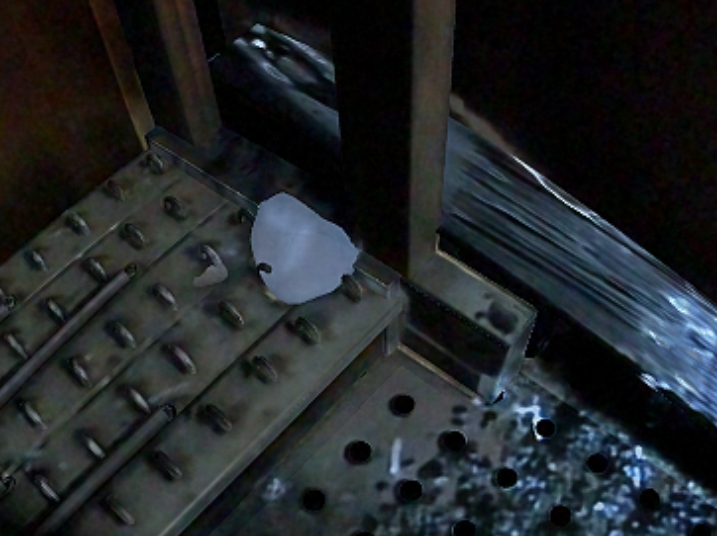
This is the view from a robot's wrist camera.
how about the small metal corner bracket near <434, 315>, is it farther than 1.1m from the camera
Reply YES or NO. NO
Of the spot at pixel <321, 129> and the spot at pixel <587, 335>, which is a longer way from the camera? The spot at pixel <321, 129>
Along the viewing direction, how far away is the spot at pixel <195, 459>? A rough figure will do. 0.41m
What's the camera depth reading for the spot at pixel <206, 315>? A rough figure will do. 0.48m
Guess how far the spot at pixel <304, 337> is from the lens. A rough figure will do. 0.47m
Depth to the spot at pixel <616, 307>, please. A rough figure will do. 0.43m
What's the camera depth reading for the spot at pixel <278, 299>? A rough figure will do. 0.49m
